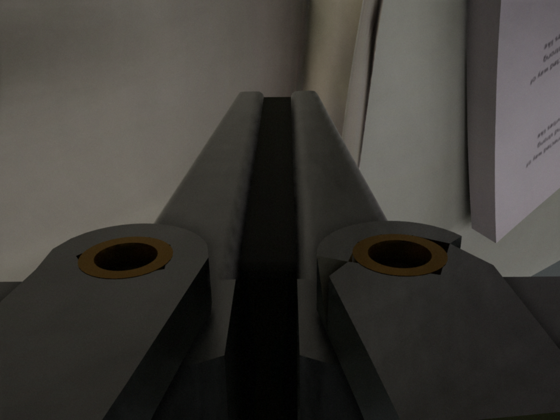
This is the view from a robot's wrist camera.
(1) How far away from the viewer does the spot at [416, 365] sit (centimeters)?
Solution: Looks like 3.0cm.
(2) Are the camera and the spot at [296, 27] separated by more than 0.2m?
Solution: yes
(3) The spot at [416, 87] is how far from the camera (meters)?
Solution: It's roughly 0.344m from the lens.
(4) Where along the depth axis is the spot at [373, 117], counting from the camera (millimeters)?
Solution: Approximately 335mm.
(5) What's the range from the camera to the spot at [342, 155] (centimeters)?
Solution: 7.5cm or so.
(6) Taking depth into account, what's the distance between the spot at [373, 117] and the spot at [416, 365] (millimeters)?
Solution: 313mm
